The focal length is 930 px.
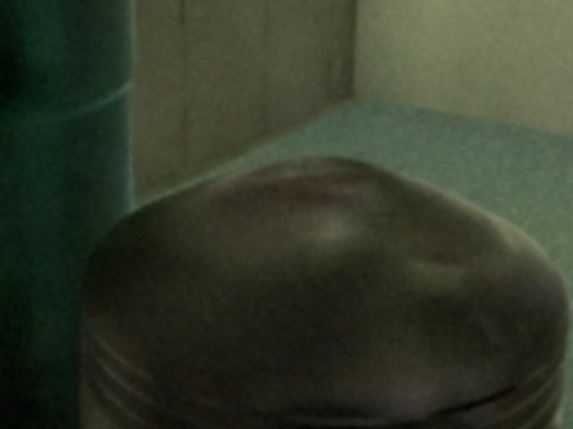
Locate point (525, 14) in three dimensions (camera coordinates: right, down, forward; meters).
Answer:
(0.154, -0.129, 0.598)

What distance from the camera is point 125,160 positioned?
0.203 m

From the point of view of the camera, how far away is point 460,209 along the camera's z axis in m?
0.134

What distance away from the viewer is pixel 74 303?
194mm

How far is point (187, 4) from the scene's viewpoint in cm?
50.0

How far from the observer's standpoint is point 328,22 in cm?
63.3

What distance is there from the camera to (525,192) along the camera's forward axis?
0.517 m

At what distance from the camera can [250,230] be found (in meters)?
0.121

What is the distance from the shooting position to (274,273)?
11.5cm

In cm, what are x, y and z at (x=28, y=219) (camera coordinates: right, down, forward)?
(-4.9, 0.1, 17.8)

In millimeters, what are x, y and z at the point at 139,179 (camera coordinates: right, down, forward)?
(-79, -19, 502)

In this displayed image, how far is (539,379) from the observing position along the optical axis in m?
0.117
